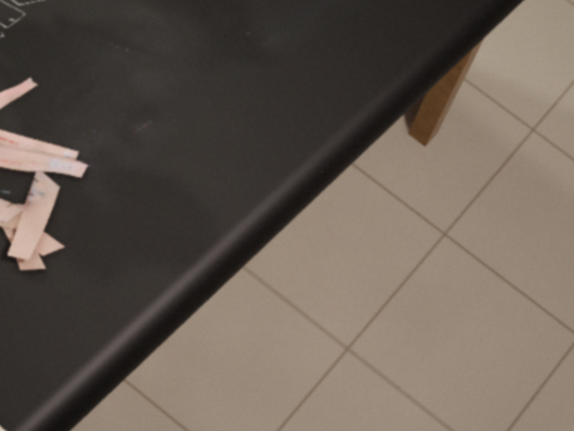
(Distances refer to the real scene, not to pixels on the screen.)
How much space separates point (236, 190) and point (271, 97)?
0.213 m

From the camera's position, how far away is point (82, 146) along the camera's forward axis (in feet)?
9.719

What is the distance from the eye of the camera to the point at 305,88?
10.101 feet

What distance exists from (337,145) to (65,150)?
1.620 ft

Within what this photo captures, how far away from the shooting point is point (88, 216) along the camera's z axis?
9.496 feet

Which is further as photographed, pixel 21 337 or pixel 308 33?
pixel 308 33

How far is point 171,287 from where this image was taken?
2.846 m

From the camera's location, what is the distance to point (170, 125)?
3.006 metres

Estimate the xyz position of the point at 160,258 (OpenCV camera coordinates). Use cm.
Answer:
(-22.1, 7.4, 287.1)

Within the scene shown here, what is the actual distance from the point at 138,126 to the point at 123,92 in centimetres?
7.8

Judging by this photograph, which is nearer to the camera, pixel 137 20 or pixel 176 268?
pixel 176 268

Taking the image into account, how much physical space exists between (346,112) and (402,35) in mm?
215

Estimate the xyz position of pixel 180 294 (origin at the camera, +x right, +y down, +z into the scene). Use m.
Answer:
(-0.184, 0.136, 2.841)

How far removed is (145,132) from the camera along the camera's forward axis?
299.2cm

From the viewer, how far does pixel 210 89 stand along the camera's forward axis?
3.053 meters

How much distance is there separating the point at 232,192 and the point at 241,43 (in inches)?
12.87

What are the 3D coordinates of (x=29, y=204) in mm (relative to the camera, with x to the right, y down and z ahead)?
(-450, -20, 2880)

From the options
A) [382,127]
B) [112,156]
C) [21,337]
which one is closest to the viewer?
[21,337]

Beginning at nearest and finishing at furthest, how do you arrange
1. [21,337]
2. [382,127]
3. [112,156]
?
1. [21,337]
2. [112,156]
3. [382,127]

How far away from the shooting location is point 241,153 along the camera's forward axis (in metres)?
2.993

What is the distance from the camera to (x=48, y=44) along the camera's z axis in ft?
10.042

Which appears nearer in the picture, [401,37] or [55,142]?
[55,142]

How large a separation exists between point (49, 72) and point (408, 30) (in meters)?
0.692
